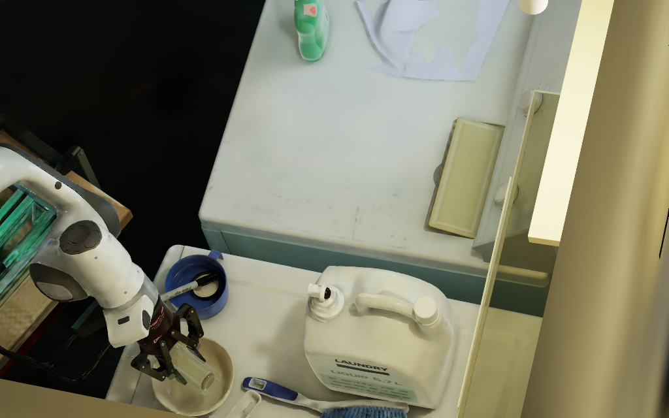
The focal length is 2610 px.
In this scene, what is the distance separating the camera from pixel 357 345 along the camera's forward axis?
4.12 m

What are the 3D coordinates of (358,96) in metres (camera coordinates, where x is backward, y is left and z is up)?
(-4.660, -0.044, 0.200)

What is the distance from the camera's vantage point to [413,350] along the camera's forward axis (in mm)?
4125

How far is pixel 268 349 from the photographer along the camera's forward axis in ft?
14.33

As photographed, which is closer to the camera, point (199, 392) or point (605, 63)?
point (605, 63)

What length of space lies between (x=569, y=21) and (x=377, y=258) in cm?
52.9

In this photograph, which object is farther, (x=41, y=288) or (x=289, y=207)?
(x=289, y=207)

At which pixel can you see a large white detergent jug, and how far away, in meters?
(379, 348), 4.117 meters

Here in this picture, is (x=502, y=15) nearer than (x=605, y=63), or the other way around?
(x=605, y=63)

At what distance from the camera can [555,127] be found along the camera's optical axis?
3604mm

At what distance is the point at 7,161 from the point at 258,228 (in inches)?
24.75

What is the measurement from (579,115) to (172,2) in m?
2.46

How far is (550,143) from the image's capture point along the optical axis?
11.793 ft

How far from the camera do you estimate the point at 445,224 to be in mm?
4490

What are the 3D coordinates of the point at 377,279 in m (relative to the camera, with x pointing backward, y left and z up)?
(-4.167, -0.068, -0.113)

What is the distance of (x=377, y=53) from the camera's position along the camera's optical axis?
4.69 metres

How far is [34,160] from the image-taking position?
4.12 metres

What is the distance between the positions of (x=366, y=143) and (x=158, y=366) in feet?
1.91
